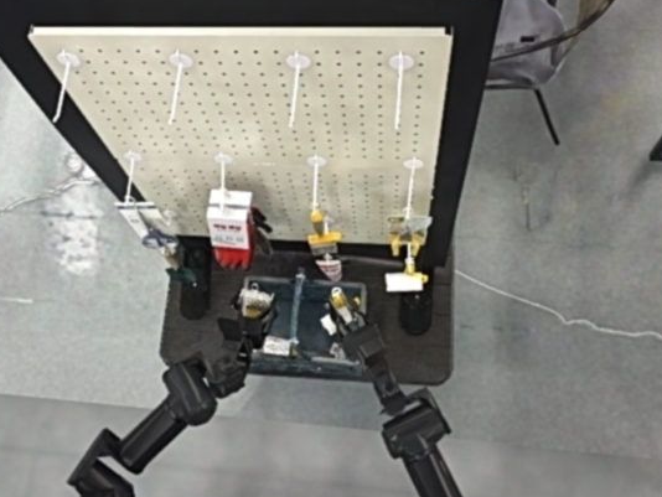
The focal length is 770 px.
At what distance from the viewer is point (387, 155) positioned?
1367mm

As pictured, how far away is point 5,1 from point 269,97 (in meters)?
0.416

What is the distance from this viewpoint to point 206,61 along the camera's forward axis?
1121mm

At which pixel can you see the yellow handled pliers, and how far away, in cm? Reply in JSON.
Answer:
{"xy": [406, 229], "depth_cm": 144.5}

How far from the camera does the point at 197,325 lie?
2.024 m

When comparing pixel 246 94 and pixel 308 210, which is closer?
pixel 246 94

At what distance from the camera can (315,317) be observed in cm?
200.7

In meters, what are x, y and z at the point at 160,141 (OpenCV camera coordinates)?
(-0.307, -0.192, 1.373)

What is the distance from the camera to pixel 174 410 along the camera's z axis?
5.068 ft

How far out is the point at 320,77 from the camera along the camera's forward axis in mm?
1144

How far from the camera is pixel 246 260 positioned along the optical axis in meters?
1.570

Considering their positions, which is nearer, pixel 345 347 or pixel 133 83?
pixel 133 83

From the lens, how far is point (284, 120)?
1.273 metres

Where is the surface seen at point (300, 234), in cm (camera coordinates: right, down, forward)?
(-7.0, -3.1, 176.7)

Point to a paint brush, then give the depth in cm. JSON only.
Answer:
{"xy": [325, 244], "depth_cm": 156.1}

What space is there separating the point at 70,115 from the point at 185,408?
0.615 m

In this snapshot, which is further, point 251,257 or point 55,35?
point 251,257

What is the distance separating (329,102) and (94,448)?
0.864 m

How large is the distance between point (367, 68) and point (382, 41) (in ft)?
0.228
